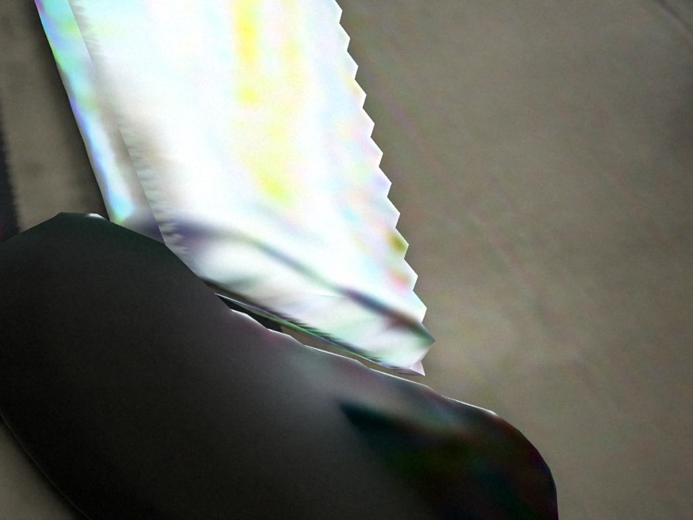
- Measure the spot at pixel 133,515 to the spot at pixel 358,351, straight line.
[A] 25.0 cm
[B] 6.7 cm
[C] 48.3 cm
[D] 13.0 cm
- B
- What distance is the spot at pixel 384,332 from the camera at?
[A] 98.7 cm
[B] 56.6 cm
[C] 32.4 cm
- B
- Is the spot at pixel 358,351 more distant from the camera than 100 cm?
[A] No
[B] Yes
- A
